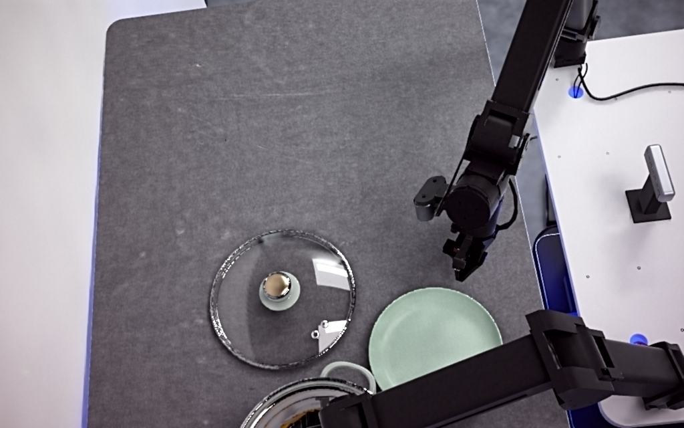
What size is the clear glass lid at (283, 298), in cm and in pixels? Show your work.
Actual size ~ 23.7 cm
Opposite edges: (230, 352), (335, 246)
Size in the image = sqrt((335 - 230)**2 + (352 - 246)**2) = 149 px
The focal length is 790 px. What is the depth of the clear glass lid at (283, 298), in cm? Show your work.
Distance from the camera = focal length * actual size / size in the image = 790 * 23.7 / 149 = 125.7 cm
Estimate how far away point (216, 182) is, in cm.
138.9
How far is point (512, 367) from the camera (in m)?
0.796
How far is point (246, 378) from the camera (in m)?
1.224
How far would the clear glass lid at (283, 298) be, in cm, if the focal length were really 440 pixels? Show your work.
Distance from the camera = focal length * actual size / size in the image = 440 * 23.7 / 149 = 70.0 cm
